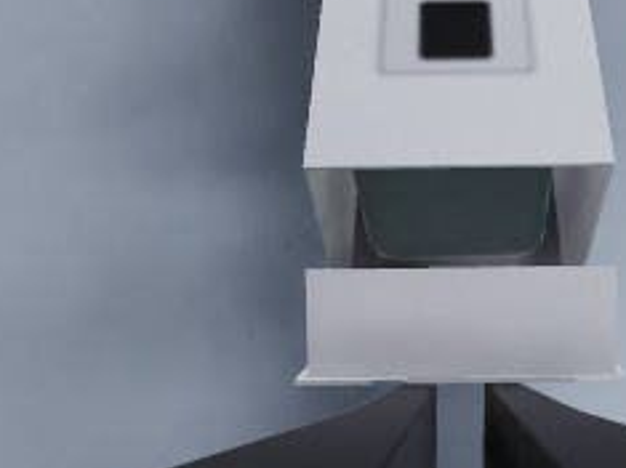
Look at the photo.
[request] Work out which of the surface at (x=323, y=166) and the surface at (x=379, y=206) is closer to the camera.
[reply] the surface at (x=323, y=166)
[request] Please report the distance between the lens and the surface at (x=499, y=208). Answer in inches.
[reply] 4.8 inches
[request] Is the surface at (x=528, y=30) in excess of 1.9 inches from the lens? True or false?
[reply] true
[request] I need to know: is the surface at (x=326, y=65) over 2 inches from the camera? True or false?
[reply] true
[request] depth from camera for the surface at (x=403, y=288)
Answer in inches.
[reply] 3.6 inches
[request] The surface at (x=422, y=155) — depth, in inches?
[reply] 3.9 inches
